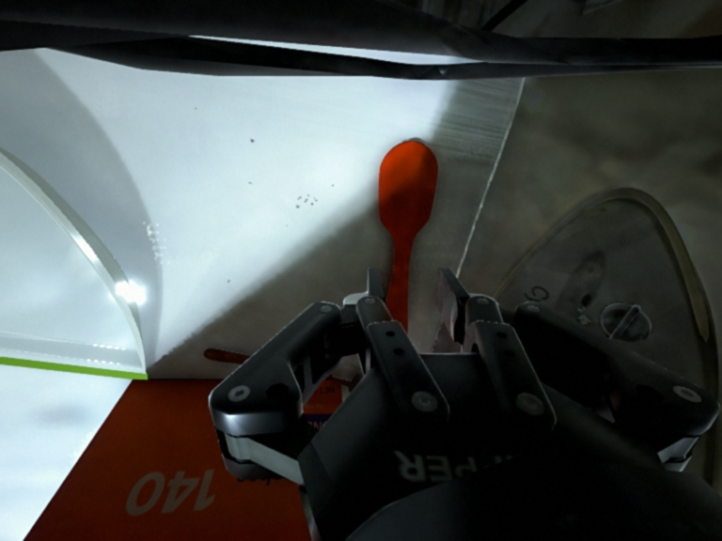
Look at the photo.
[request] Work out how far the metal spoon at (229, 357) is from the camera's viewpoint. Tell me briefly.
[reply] The metal spoon at (229, 357) is at a depth of 9.0 in.
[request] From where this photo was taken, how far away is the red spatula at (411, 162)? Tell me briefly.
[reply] In camera coordinates, the red spatula at (411, 162) has a depth of 6.9 in.
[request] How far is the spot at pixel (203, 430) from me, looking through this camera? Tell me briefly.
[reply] The depth of the spot at pixel (203, 430) is 7.9 in.
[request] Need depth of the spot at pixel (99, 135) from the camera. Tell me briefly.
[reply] From the lens, the spot at pixel (99, 135) is about 6.1 in away.
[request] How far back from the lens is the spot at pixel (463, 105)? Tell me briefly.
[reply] In camera coordinates, the spot at pixel (463, 105) has a depth of 6.7 in.
